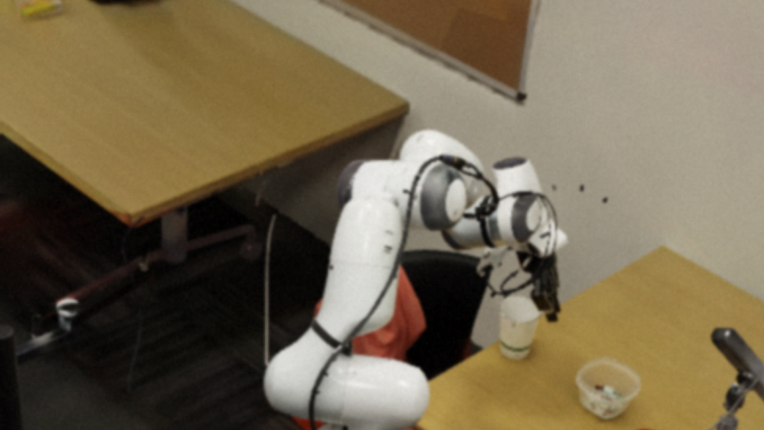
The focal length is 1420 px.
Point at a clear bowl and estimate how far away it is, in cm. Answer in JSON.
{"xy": [629, 380], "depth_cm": 287.6}
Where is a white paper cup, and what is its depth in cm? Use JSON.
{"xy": [527, 314], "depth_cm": 299.2}
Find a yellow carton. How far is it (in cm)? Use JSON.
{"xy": [41, 3], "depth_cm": 398.1}
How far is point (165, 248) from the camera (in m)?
4.101
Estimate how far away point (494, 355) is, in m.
2.980
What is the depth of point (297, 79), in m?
3.877
